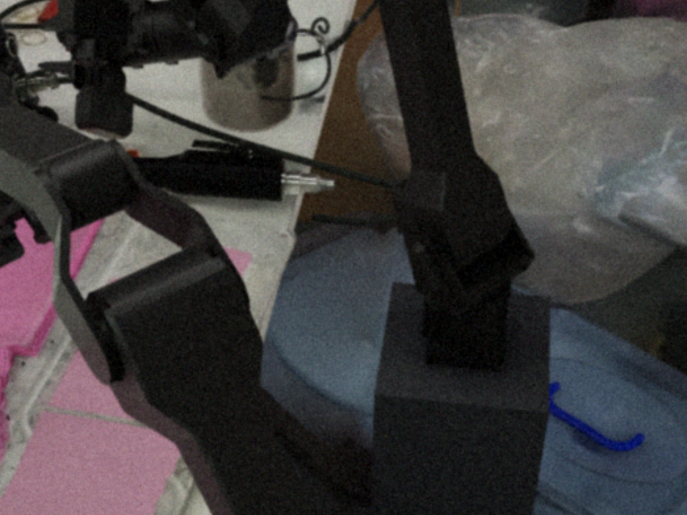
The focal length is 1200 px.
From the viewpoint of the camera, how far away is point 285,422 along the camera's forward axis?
1598 millimetres

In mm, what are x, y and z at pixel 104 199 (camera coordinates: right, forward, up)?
(-123, 616, 30)

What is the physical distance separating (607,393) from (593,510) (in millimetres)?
212

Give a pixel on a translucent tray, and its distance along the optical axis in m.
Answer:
(25, 406), 0.942 m

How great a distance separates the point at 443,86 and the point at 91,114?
1.246 feet

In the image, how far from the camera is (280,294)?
1.817 m

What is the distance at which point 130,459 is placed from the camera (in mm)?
900

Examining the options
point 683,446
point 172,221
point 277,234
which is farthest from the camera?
point 683,446

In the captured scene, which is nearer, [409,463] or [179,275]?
[179,275]

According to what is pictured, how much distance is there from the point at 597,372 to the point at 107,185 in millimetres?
1165

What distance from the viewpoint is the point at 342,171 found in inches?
47.39

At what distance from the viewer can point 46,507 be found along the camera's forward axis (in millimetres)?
864

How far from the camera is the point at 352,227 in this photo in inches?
76.92

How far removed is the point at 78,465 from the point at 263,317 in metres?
0.217

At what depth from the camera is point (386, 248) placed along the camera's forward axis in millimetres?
1917

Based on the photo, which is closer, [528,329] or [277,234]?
[528,329]

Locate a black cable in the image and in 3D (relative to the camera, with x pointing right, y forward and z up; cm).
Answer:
(172, 117), at (-17.3, 120.9, 14.1)

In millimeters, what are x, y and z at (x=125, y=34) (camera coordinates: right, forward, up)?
(-200, 1097, 204)

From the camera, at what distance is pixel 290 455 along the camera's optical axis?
1.583 metres
